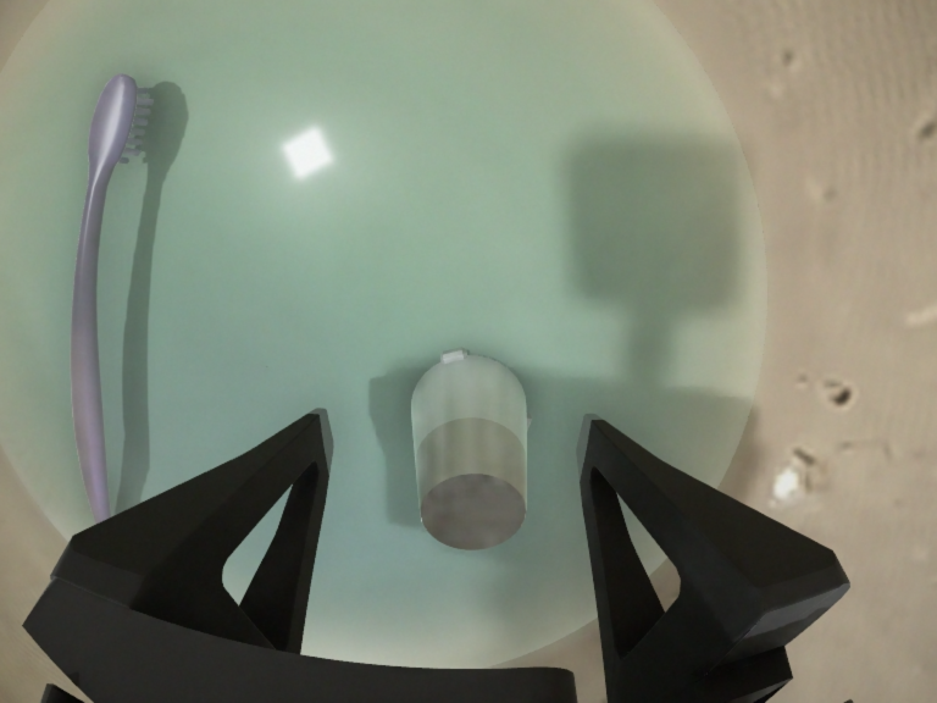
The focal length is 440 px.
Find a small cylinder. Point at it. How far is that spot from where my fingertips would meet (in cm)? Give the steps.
Where the fingertips would meet: at (455, 430), depth ≈ 11.7 cm
Small cylinder: at (475, 503), depth ≈ 9.2 cm
Forward = object depth − fingertip depth = 9.2 − 11.7 = -2.5 cm
Right of the fingertips ≈ 0.5 cm
Down from the fingertips ≈ 1.2 cm
Distance = √(forward² + right² + down²) = √((-2.5)² + 0.5² + 1.2²) = 2.8 cm
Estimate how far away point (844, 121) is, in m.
0.06
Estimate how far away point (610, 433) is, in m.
0.10
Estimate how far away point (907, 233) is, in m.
0.06
